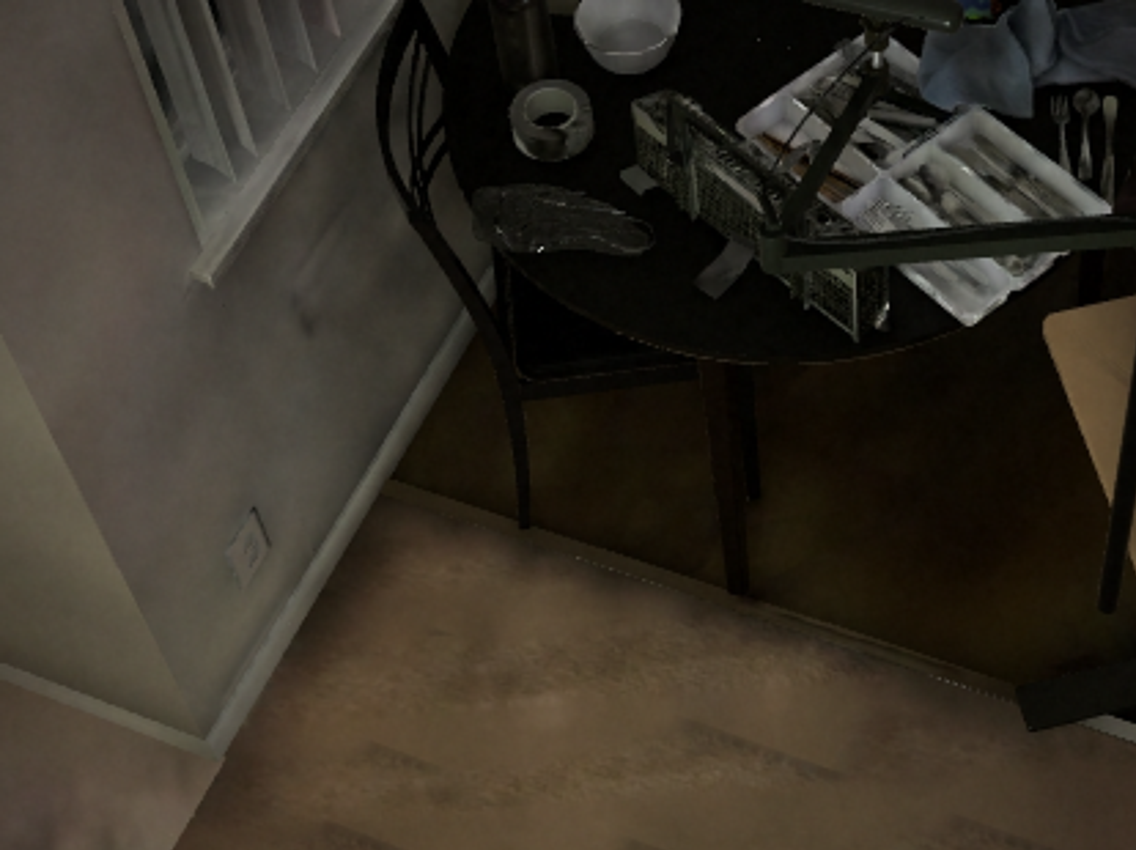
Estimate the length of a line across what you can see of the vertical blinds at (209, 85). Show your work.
Physical size ≈ 8.9 cm
Opposite edges: (171, 98), (232, 78)
Apparent size = √((232 - 171)² + (98 - 78)²) = 64 px
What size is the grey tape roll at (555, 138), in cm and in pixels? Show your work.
Physical size ≈ 12.1 cm
Opposite edges: (510, 120), (592, 120)
Apparent size = 592 - 510 = 82 px
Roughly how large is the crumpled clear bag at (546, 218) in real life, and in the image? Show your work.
Physical size ≈ 25.3 cm
Opposite edges: (472, 216), (642, 221)
Apparent size = √((642 - 472)² + (221 - 216)²) = 170 px
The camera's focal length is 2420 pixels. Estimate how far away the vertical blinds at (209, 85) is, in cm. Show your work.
Depth = focal length × physical size / apparent size = 2420 × 8.9 / 64 = 336.5 cm
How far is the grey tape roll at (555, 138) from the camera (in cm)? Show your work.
Depth = focal length × physical size / apparent size = 2420 × 12.1 / 82 = 357.1 cm
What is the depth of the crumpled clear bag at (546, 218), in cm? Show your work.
Depth = focal length × physical size / apparent size = 2420 × 25.3 / 170 = 360.2 cm
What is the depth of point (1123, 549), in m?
2.866
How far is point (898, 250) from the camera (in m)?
2.415
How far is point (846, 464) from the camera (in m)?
4.140
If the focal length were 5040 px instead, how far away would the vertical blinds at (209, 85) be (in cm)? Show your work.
Depth = focal length × physical size / apparent size = 5040 × 8.9 / 64 = 700.9 cm
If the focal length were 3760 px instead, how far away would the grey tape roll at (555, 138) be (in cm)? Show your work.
Depth = focal length × physical size / apparent size = 3760 × 12.1 / 82 = 554.8 cm
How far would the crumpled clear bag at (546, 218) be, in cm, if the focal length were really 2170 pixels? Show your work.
Depth = focal length × physical size / apparent size = 2170 × 25.3 / 170 = 322.9 cm
